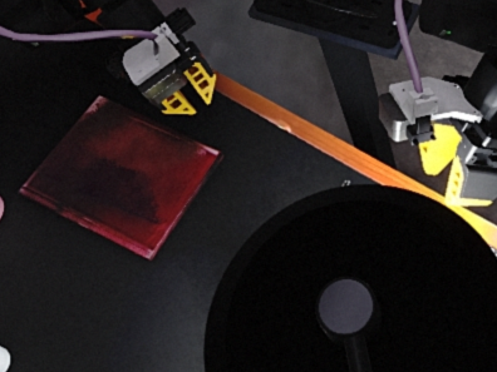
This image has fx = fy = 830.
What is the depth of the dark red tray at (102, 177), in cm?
98.0
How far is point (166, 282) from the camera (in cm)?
91.1
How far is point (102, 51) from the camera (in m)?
1.09
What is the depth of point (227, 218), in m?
0.94
